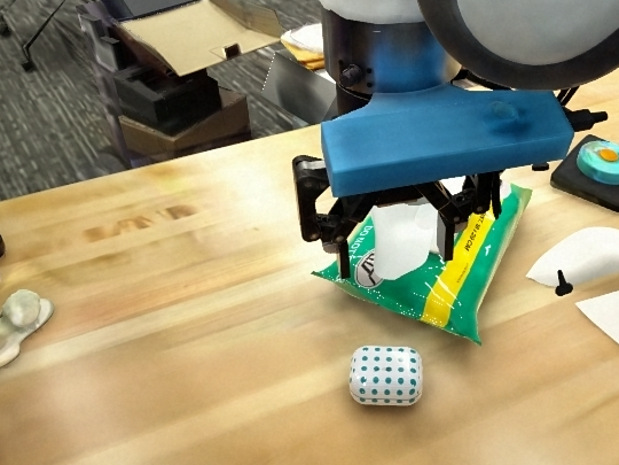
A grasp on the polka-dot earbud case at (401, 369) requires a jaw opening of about 0.061 meters.
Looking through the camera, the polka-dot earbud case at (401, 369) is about 0.539 meters away.
